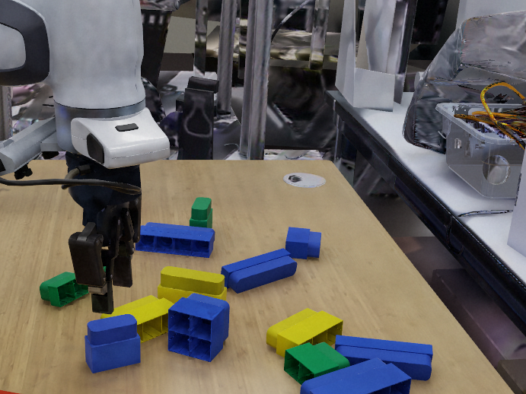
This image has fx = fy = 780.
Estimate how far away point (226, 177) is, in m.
1.677
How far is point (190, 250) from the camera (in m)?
1.315
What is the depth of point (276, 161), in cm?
180.2
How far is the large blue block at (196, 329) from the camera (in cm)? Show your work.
Real size: about 8.3 cm
Endpoints: (189, 356), (205, 296)
Size in the image = sqrt((205 - 189)^2 + (356 - 296)^2) = 62 px
Distance = focal length * real size / size in the image = 780 * 8.3 / 62 = 104.4 cm
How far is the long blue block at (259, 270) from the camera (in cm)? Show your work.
Real size: about 4.8 cm
Endpoints: (255, 256), (264, 284)
Size in the image = sqrt((264 - 255)^2 + (284 - 256)^2) = 29 px
Distance = focal length * real size / size in the image = 780 * 4.8 / 29 = 129.1 cm
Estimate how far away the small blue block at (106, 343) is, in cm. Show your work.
Real size: about 6.9 cm
Endpoints: (85, 348), (139, 337)
Size in the image = sqrt((139 - 85)^2 + (348 - 337)^2) = 55 px
Distance = focal length * real size / size in the image = 780 * 6.9 / 55 = 97.9 cm
